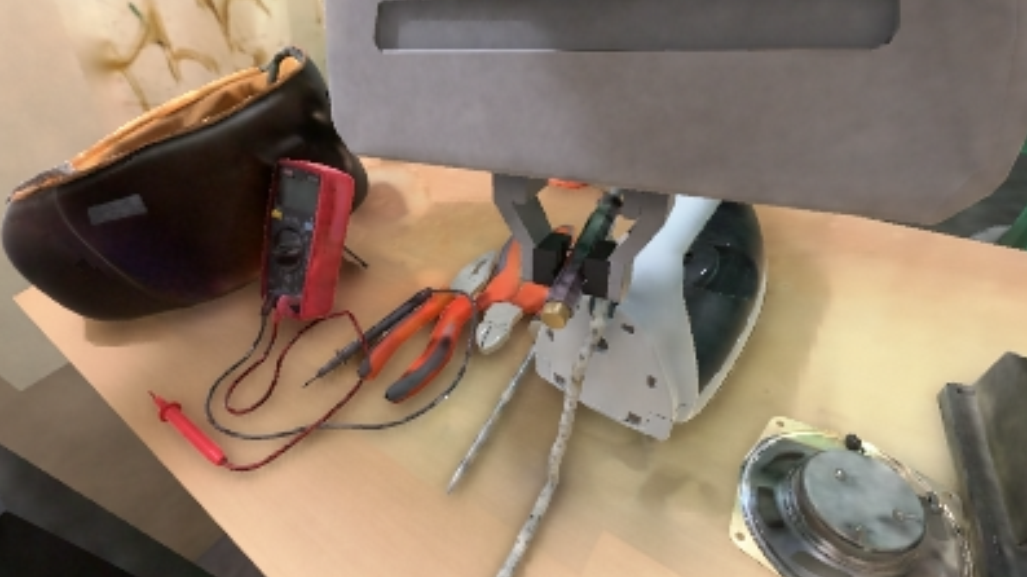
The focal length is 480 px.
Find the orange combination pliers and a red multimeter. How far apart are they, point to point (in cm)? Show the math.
Orange combination pliers: at (378, 353), depth ≈ 36.1 cm
Red multimeter: at (306, 190), depth ≈ 38.6 cm
Gap in the image plane ≈ 14.3 cm
Depth gap = 38.6 − 36.1 = 2.5 cm
Straight-line distance = √(gap in the image plane² + depth gap²) = √(14.3² + 2.5²) = 14.5 cm
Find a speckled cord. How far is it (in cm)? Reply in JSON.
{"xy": [598, 322], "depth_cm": 22.1}
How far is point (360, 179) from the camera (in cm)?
53.3
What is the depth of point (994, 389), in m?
0.257
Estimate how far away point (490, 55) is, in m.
0.147
